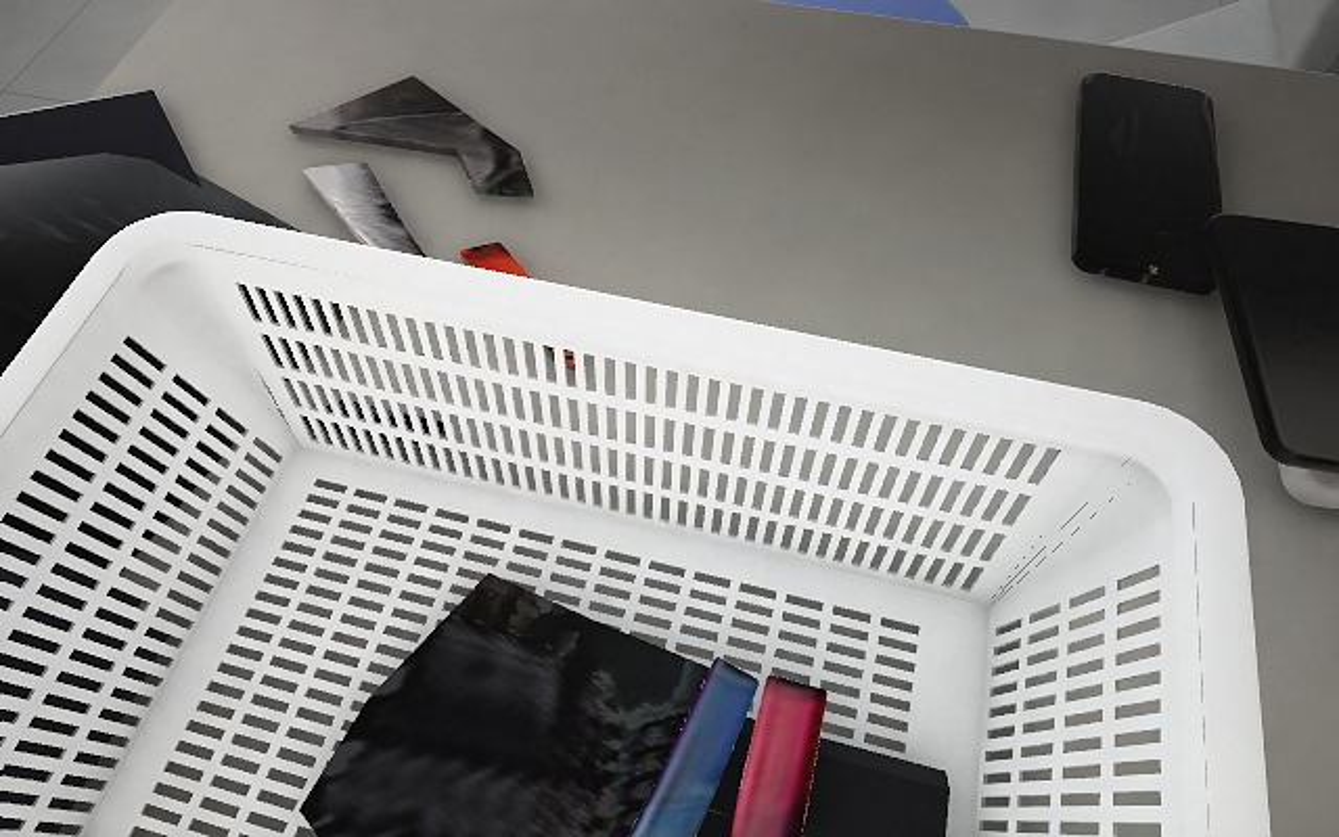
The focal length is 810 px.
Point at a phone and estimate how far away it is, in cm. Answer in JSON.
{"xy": [1164, 191], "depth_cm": 44.0}
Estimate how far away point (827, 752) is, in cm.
29.2
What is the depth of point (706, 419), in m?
0.29
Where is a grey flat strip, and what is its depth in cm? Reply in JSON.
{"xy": [354, 199], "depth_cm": 44.9}
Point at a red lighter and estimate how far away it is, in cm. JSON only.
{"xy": [781, 706], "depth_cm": 29.0}
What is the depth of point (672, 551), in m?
0.35
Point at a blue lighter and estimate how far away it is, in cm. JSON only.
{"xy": [695, 777], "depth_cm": 27.6}
